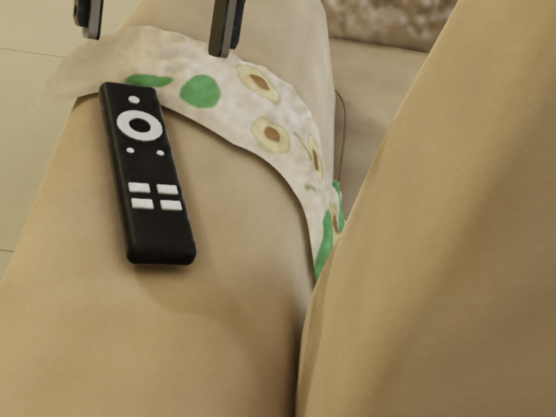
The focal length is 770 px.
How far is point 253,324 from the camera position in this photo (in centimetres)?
46.8

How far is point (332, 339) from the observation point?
1.230ft

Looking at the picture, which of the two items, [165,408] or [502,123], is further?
[165,408]

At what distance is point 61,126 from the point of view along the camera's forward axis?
4.915 ft

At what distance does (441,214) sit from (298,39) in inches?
21.07

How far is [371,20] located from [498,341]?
0.91m

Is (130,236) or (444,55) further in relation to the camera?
(130,236)

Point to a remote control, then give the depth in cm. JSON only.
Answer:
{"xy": [171, 234], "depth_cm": 45.5}

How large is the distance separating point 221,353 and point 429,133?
20.5 centimetres

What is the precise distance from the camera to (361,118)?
3.023 ft

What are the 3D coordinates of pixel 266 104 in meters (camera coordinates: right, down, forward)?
(-0.009, -0.083, 0.615)

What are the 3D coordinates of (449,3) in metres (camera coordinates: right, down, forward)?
(0.249, -0.298, 1.111)

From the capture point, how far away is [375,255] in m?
0.32

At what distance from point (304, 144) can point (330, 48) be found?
48.1 centimetres

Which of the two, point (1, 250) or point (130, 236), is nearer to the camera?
point (130, 236)

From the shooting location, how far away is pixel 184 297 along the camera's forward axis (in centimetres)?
45.1

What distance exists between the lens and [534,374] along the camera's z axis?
27.8 cm

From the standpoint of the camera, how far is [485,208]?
23.6 centimetres
